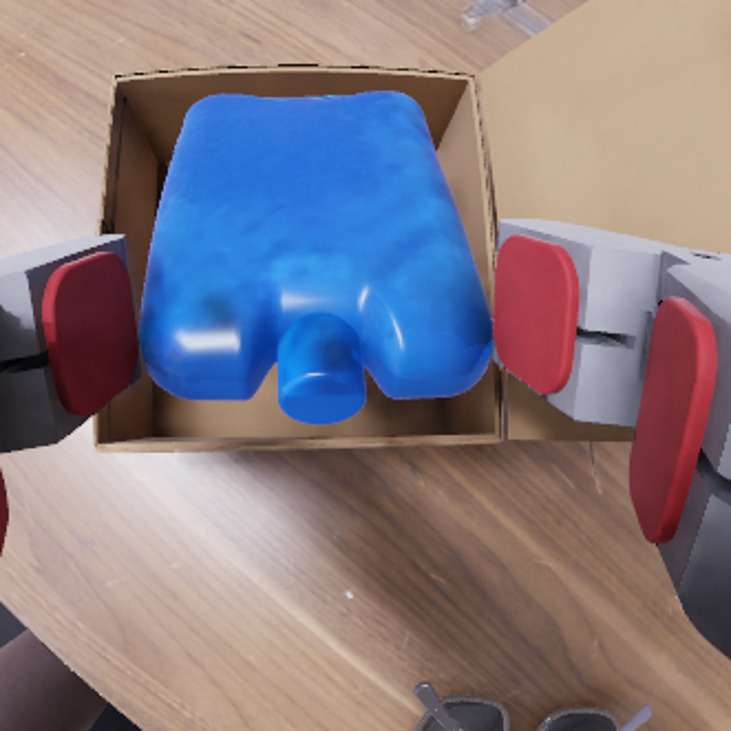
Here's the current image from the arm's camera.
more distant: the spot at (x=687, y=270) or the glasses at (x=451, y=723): The glasses at (x=451, y=723)
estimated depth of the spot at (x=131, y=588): 27.3 centimetres
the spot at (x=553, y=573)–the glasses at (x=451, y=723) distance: 9.6 centimetres
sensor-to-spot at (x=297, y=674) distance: 27.7 centimetres
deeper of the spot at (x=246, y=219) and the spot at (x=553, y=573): The spot at (x=553, y=573)
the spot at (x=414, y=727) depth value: 28.0 centimetres
